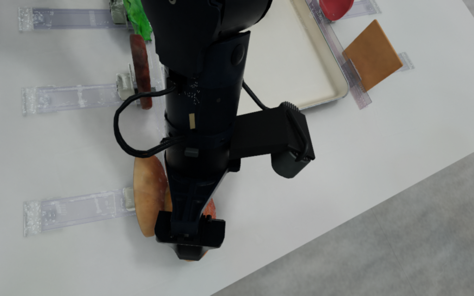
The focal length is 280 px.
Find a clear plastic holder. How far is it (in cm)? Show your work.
Position in the image: (96, 206)
Opposite edges: (75, 196), (80, 224)
Size in the image = sqrt((80 - 75)^2 + (224 - 196)^2) = 28 px
Real size ≈ 3.4 cm
Depth = focal length * real size / size in the image = 280 * 3.4 / 28 = 34.0 cm
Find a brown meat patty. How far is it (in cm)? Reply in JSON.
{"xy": [140, 70], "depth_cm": 30.3}
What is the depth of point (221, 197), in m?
0.380
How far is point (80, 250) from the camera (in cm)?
31.9
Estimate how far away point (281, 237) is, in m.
0.384
